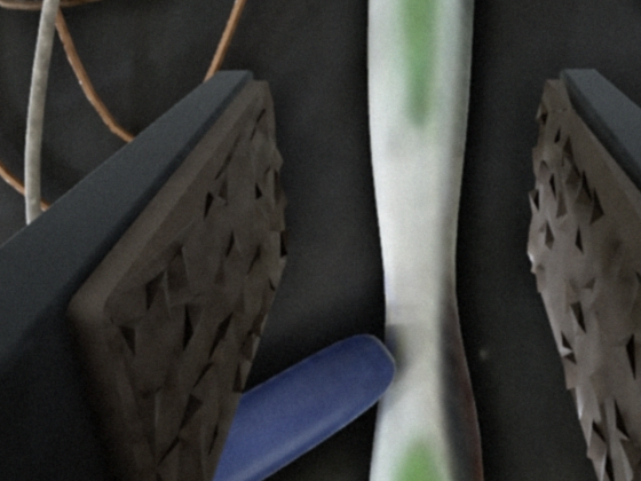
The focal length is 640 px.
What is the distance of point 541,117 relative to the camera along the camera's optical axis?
0.07m

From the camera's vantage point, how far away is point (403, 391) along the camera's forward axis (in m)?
0.10

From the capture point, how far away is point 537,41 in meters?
0.10

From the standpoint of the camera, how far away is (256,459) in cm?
9.5

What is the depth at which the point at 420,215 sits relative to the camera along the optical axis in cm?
9.4

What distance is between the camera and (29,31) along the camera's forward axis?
0.11 metres

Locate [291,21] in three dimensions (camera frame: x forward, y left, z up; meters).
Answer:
(0.102, 0.004, 0.035)

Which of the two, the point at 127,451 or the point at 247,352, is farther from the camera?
the point at 247,352

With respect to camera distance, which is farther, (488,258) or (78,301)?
(488,258)

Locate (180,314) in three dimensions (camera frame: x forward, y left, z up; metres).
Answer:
(0.049, 0.010, -0.005)

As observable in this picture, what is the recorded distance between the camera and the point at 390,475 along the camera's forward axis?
0.10 m

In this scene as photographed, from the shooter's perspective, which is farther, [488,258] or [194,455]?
[488,258]

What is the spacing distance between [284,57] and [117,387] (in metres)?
0.07

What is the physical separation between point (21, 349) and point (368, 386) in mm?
64

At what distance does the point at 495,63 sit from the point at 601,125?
0.05 metres

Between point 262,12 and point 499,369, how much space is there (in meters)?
0.07

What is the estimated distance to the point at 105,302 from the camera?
3.8 centimetres
